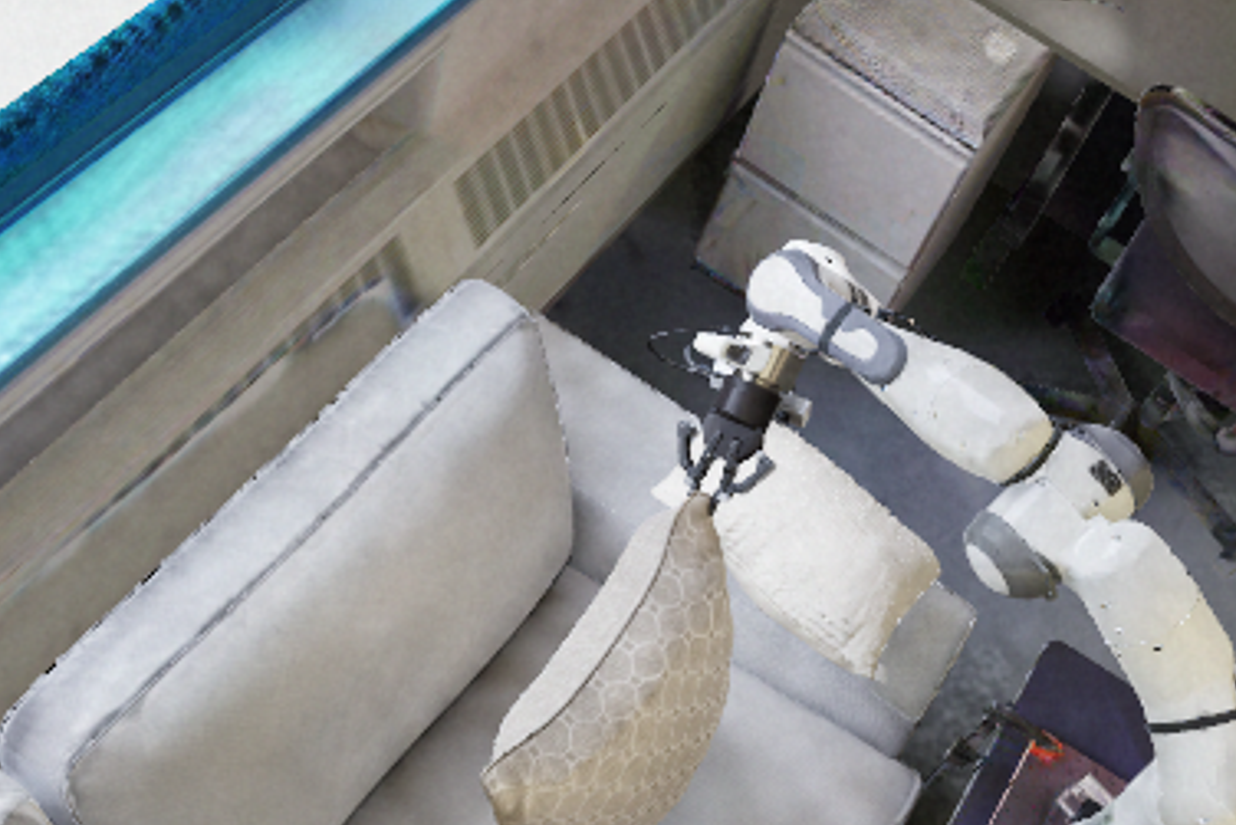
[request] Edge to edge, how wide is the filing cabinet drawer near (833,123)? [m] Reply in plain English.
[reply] About 0.38 m.
